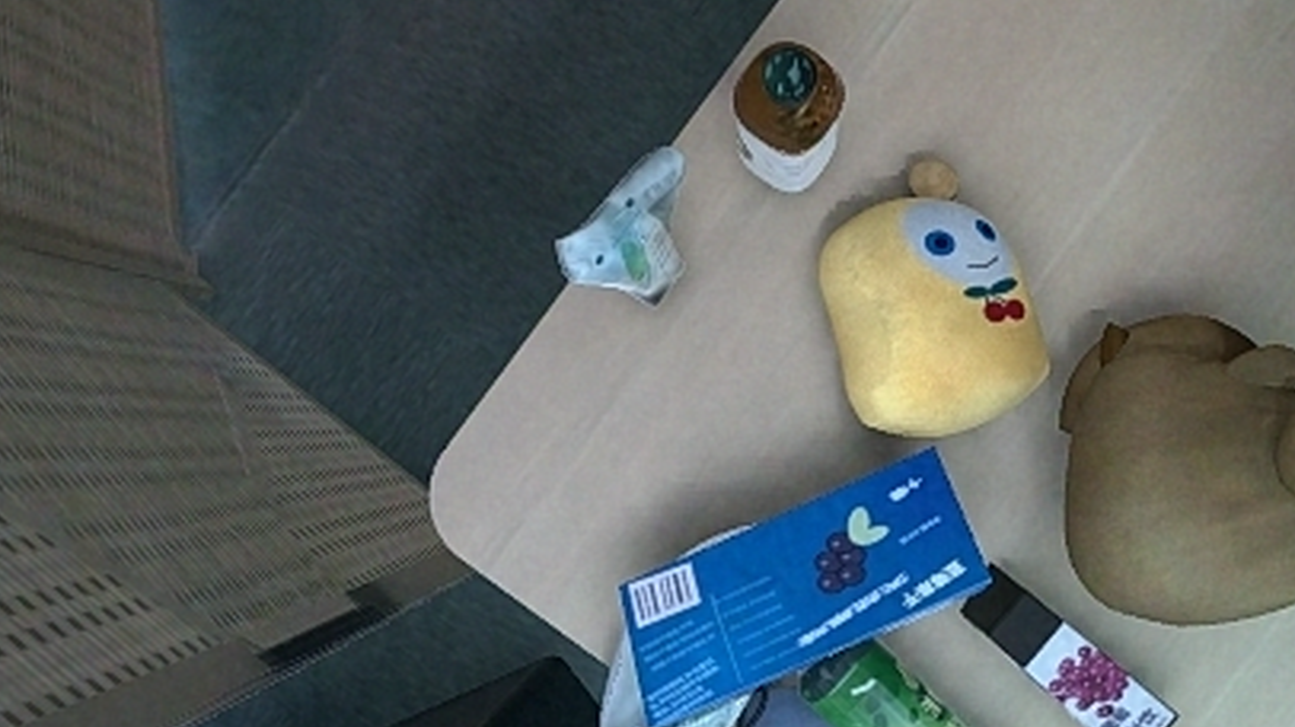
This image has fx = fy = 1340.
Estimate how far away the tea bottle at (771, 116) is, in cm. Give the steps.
Real span ≈ 5.9 cm
Opposite edges: (736, 116), (838, 116)
Apparent span = 838 - 736 = 102 px
Depth = focal length × real span / apparent span = 1340 × 5.9 / 102 = 77.5 cm
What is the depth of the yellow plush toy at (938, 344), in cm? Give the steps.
Real span ≈ 16.1 cm
Opposite edges: (891, 201), (967, 430)
Apparent span = √((967 - 891)² + (430 - 201)²) = 241 px
Depth = focal length × real span / apparent span = 1340 × 16.1 / 241 = 89.5 cm
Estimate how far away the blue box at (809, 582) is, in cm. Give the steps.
Real span ≈ 22.6 cm
Opposite edges: (635, 657), (963, 516)
Apparent span = √((963 - 635)² + (657 - 516)²) = 357 px
Depth = focal length × real span / apparent span = 1340 × 22.6 / 357 = 84.8 cm
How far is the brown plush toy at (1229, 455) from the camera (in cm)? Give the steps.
Real span ≈ 19.7 cm
Opposite edges: (1222, 322), (1238, 621)
Apparent span = √((1238 - 1222)² + (621 - 322)²) = 299 px
Depth = focal length × real span / apparent span = 1340 × 19.7 / 299 = 88.3 cm
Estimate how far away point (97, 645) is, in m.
0.732
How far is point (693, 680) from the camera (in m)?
0.847
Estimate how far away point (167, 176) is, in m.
1.594
